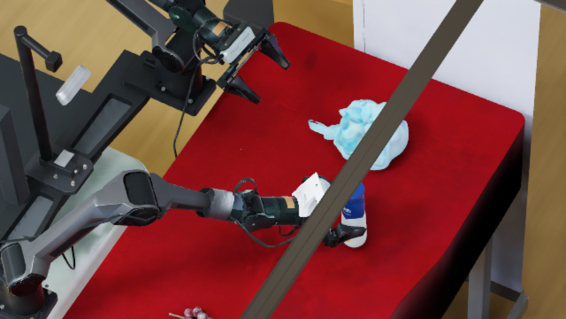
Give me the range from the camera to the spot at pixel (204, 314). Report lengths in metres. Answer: 4.43 meters.
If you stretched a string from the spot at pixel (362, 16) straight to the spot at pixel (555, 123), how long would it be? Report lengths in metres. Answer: 1.02 meters.
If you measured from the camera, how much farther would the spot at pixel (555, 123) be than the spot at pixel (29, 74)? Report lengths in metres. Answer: 1.27 meters.
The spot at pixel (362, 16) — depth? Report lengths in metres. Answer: 4.82 meters.
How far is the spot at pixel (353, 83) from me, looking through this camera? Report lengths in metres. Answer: 4.82 meters.
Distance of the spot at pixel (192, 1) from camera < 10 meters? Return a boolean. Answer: True
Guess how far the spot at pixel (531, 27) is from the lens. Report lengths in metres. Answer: 4.55 meters.
